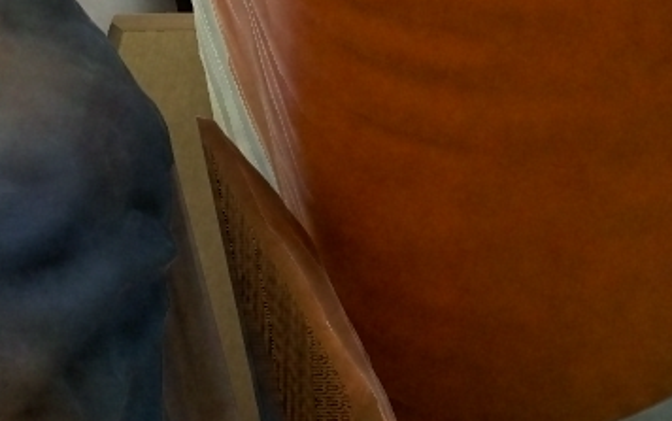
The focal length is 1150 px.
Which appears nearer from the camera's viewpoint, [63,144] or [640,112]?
[640,112]

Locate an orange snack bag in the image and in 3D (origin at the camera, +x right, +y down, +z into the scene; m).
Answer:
(280, 289), at (-0.010, 0.014, 0.197)

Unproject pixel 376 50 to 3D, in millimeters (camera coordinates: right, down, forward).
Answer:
(6, -25, 182)

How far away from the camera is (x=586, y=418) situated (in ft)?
0.857

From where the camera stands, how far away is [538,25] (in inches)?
6.72

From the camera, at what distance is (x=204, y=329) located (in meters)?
0.293

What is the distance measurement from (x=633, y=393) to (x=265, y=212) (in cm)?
10.2

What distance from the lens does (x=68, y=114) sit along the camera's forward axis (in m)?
0.226

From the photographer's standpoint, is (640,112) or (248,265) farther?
(248,265)

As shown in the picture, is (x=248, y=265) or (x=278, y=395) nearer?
(x=248, y=265)

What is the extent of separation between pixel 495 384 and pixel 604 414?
0.033m

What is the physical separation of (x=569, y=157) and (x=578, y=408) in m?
0.085

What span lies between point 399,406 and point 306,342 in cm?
7.8

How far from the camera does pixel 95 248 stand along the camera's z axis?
232 millimetres

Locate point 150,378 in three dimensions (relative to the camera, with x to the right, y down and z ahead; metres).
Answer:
(-0.043, 0.039, 0.263)

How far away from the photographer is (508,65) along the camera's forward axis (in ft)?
0.577

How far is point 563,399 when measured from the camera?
25.2 centimetres

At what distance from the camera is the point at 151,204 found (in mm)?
248
